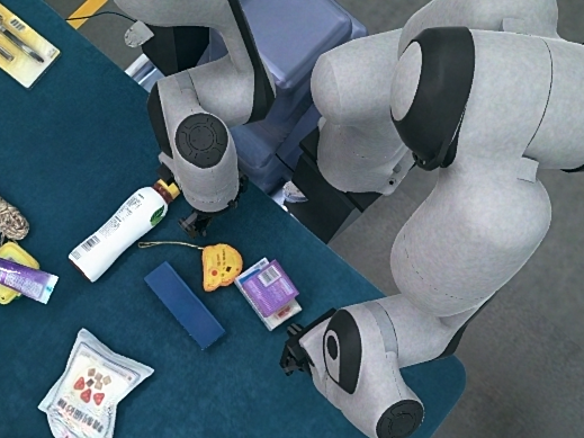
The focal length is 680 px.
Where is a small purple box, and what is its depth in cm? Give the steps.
Location: (264, 286)
Opposite edges: (257, 272), (282, 306)
Size in pixels = √((282 − 257)² + (306 − 272)²) = 42 px
Actual size ≈ 6.9 cm
Depth = focal length × actual size ÷ size in pixels = 680 × 6.9 ÷ 42 = 111.7 cm
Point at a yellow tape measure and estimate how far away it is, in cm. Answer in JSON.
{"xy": [215, 264], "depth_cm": 116.9}
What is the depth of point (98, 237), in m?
1.155
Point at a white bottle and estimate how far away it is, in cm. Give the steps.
Location: (99, 250)
Opposite edges: (79, 270), (166, 189)
Size in pixels = √((166 − 79)² + (270 − 189)²) = 119 px
Actual size ≈ 20.2 cm
Depth = focal length × actual size ÷ size in pixels = 680 × 20.2 ÷ 119 = 115.4 cm
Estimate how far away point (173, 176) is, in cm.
103.6
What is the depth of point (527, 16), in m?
0.606
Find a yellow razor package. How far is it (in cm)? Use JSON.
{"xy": [29, 54], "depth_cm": 125.8}
